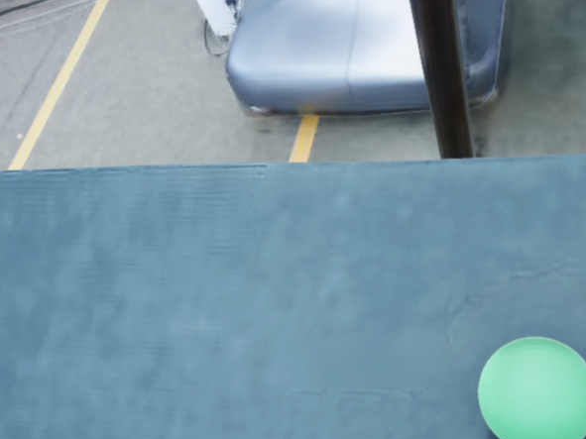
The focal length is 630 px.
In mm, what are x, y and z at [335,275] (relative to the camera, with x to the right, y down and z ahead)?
(29, 38, 419)

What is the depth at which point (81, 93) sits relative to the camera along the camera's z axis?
186.5 centimetres

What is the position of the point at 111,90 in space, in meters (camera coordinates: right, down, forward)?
(-0.500, -0.355, 1.831)

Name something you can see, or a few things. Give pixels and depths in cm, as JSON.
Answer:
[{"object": "green ball", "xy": [517, 396], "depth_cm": 28.8}]

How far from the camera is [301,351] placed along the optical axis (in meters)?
0.398

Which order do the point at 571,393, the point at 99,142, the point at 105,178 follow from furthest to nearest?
the point at 99,142 > the point at 105,178 > the point at 571,393

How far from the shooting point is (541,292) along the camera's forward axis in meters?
0.367

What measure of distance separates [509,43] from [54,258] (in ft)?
4.153

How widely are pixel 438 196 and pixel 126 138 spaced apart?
4.591 ft

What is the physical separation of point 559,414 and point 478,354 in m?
0.082

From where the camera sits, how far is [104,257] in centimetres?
49.3

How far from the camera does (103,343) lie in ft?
1.477

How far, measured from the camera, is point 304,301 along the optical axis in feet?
1.366

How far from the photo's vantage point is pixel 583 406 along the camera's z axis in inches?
11.14

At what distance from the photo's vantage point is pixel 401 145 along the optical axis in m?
1.410

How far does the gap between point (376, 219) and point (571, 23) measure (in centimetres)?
125.5

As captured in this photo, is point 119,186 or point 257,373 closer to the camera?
point 257,373

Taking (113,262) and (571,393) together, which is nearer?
(571,393)
